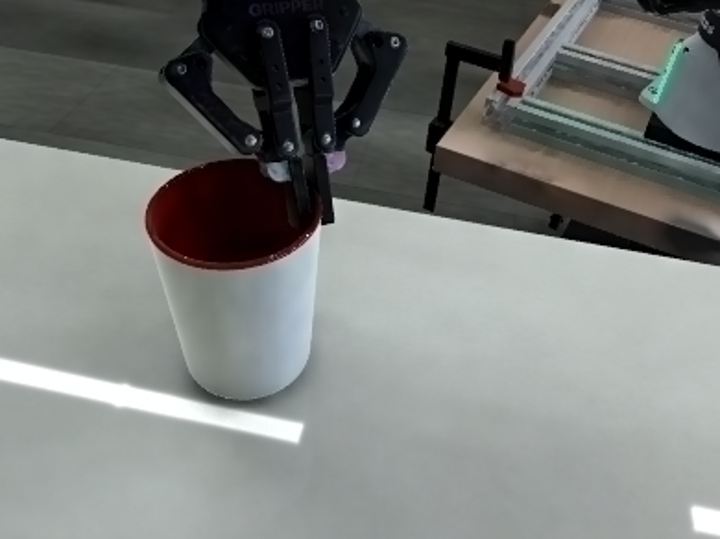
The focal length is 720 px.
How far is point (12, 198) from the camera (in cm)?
53.6
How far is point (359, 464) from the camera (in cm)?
38.4
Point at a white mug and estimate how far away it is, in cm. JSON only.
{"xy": [211, 209], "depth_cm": 41.0}
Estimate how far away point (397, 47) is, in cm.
38.2
